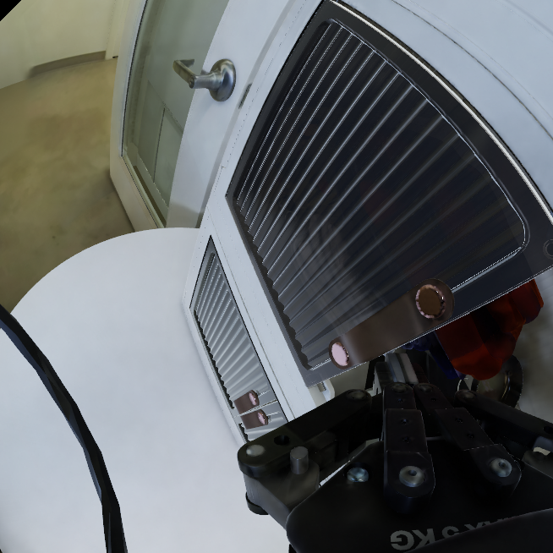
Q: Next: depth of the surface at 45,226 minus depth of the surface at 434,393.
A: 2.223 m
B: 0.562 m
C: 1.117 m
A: C: 1.117 m
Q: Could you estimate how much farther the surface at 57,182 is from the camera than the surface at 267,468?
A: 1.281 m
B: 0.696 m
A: A: 1.281 m
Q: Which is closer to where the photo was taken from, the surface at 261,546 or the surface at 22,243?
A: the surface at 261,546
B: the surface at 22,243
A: A: the surface at 261,546
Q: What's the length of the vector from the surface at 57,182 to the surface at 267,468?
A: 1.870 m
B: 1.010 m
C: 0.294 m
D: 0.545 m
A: A: 1.870 m
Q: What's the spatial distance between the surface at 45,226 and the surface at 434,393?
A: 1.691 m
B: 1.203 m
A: A: 1.691 m
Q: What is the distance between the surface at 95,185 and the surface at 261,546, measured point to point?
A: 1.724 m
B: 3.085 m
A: A: 1.724 m
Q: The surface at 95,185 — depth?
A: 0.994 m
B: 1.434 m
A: B: 1.434 m
